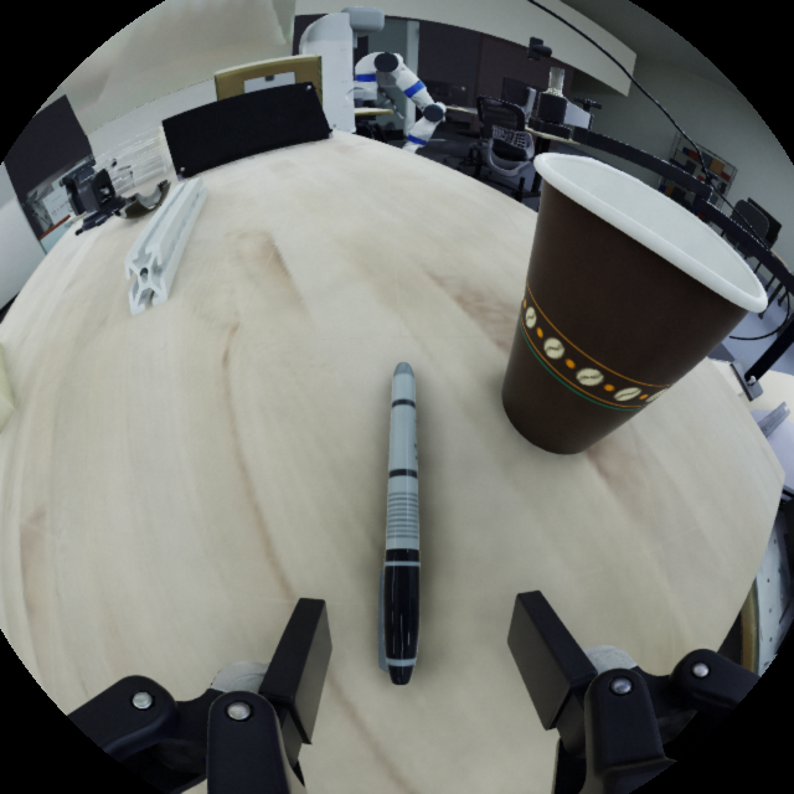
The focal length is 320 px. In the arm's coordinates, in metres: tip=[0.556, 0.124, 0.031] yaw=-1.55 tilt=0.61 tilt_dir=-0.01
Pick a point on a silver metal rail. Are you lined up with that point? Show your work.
Silver metal rail: pixel (145, 258)
Where the gripper would land if lowered vertically: (417, 614)
Gap right in the image ≈ -0.224 m
Gap up in the image ≈ 0.218 m
Image right, in the arm's axes = (cos(yaw), sin(yaw)) = (cos(-1.55), sin(-1.55)) = (0.021, -1.000)
Image up, in the arm's axes = (-sin(yaw), cos(yaw)) = (1.000, 0.021)
Move = gap right × image right + gap up × image up = -0.224 × (0.021, -1.000) + 0.218 × (1.000, 0.021) = (0.213, 0.229) m
Target = tip + move = (0.556, 0.124) + (0.213, 0.229) = (0.769, 0.353) m
Distance to move = √(0.213² + 0.229²) = 0.313 m
Lined up (within 0.02 m)? 0.313 ≥ 0.02, so no
